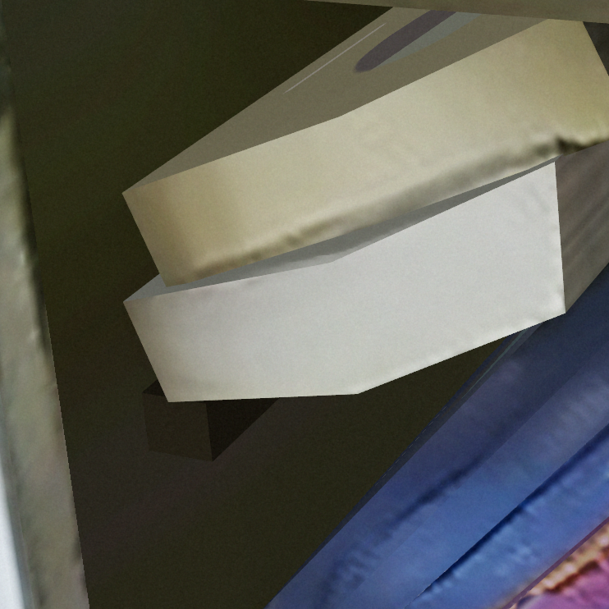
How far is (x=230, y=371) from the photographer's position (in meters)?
0.475

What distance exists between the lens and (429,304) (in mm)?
441

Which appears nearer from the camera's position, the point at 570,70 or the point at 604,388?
the point at 570,70

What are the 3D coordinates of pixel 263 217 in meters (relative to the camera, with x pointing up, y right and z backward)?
(0.020, -0.009, -0.459)

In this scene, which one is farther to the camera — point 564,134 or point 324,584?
point 324,584

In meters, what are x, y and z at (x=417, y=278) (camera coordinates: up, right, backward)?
(0.006, 0.025, -0.440)

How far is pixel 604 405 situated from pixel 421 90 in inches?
3.94

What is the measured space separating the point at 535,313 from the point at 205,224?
83 mm

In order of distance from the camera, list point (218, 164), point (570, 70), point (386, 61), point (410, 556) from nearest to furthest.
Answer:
point (570, 70), point (218, 164), point (386, 61), point (410, 556)

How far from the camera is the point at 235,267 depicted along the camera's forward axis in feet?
1.536

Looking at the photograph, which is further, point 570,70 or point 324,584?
point 324,584

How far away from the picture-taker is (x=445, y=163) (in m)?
0.431

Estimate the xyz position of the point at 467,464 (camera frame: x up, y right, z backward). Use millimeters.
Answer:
(-40, 41, -507)

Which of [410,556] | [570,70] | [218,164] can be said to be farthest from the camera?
[410,556]

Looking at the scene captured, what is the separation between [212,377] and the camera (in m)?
0.478

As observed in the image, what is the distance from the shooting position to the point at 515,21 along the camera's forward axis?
0.433 m

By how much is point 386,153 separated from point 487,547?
0.412ft

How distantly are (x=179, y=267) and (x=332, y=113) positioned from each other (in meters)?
0.057

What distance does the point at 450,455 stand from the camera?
0.508 metres

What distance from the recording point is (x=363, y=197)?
1.457 ft

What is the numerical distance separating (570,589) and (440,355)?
0.091 meters

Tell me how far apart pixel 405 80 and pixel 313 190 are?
0.032 metres

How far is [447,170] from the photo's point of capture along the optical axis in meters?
0.431
